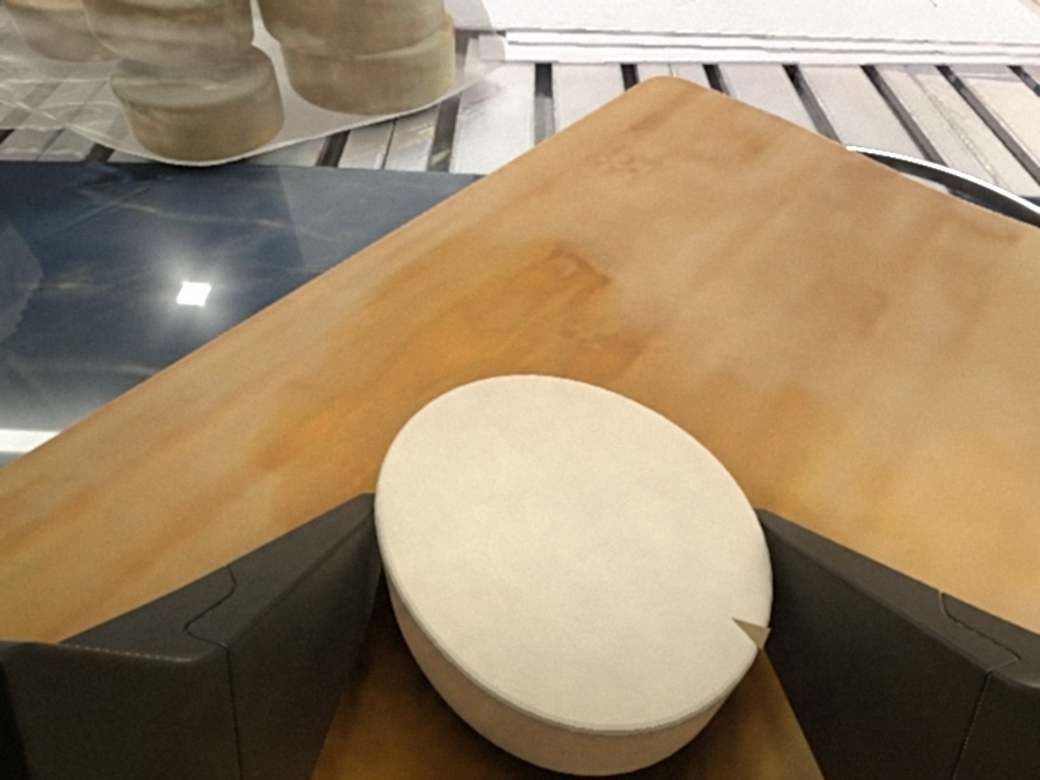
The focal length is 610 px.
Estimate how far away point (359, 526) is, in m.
0.090
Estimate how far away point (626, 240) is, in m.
0.174
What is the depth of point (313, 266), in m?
0.187
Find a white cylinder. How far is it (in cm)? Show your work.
Position in the image: (610, 522)
Edge pixels: (415, 415), (714, 713)
Apparent span = sqrt((714 - 415)^2 + (713 - 415)^2) = 422 px
Real span ≈ 6.4 cm
Depth = focal length * real span / apparent span = 610 * 6.4 / 422 = 9.3 cm
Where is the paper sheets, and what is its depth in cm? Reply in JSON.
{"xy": [714, 56], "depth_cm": 29.6}
